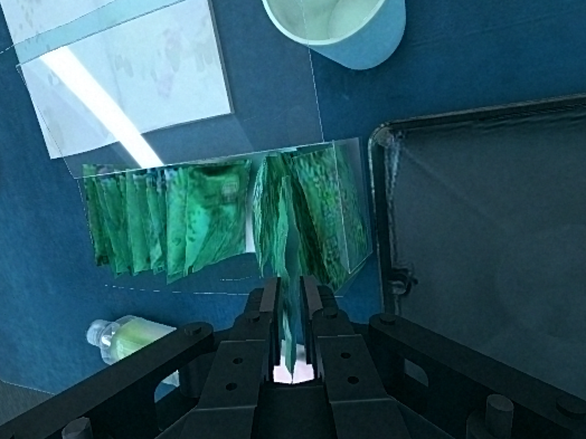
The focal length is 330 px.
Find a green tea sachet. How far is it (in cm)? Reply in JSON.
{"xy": [290, 269], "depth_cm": 15.9}
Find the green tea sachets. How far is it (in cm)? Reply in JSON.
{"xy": [93, 211], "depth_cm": 30.9}
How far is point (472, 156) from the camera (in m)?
0.254
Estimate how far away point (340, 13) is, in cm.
26.8
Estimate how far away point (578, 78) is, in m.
0.225
